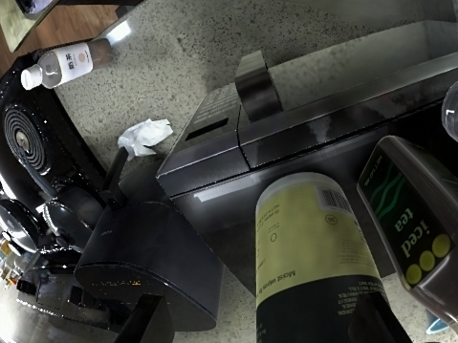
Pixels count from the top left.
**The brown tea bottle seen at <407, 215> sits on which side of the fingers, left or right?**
right

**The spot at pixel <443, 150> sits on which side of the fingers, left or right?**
right

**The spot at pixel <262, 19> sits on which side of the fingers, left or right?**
right

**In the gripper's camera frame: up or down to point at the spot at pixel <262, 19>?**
up

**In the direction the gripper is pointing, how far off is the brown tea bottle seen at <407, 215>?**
58 millimetres

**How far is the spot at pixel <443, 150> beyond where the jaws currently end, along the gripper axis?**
132 millimetres

